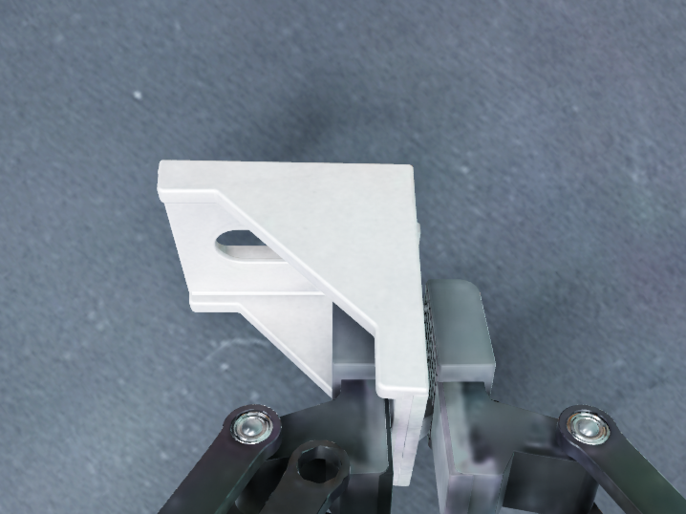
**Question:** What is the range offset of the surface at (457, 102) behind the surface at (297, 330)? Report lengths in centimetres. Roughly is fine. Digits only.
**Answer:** 5

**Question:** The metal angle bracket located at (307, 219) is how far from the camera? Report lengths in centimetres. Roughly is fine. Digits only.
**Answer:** 11

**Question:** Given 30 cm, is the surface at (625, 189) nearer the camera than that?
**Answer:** Yes.

